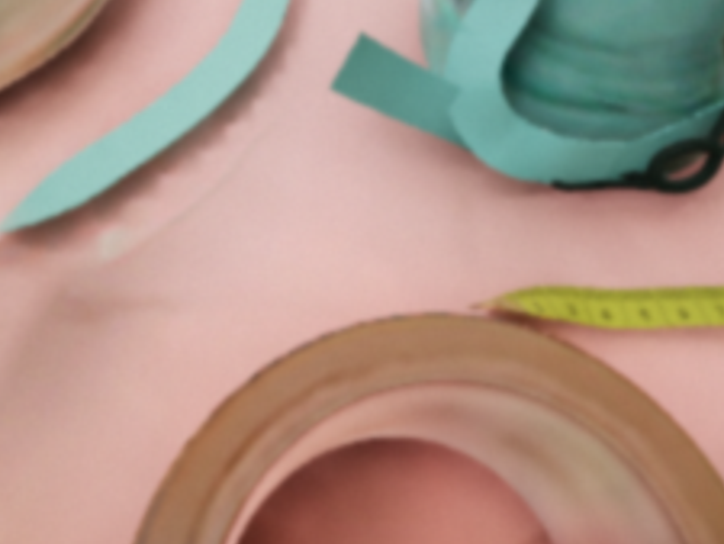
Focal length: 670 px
Input: Which is farther away in this picture, the small turquoise strip roll near [664, 14] or the spot at [323, 59]?
[A] the spot at [323, 59]
[B] the small turquoise strip roll near [664, 14]
Output: [A] the spot at [323, 59]
Input: Report the depth value at the spot at [497, 281].
[A] 9 cm
[B] 18 cm
[C] 35 cm
Output: [B] 18 cm
Input: Looking at this photo, what's the depth of the spot at [165, 156]?
[A] 10 cm
[B] 19 cm
Output: [B] 19 cm
Input: Quick one: depth of the spot at [75, 255]?
[A] 98 cm
[B] 55 cm
[C] 31 cm
[D] 17 cm
Output: [D] 17 cm
Input: Need depth of the spot at [609, 510] from the camera.
[A] 39 cm
[B] 68 cm
[C] 22 cm
[D] 12 cm
Output: [D] 12 cm
Input: What's the z-distance of the spot at [590, 452] from the camera?
[A] 12 cm
[B] 8 cm
Output: [A] 12 cm
Input: What's the camera's distance to the spot at [381, 375]?
[A] 37 cm
[B] 70 cm
[C] 20 cm
[D] 11 cm
Output: [D] 11 cm
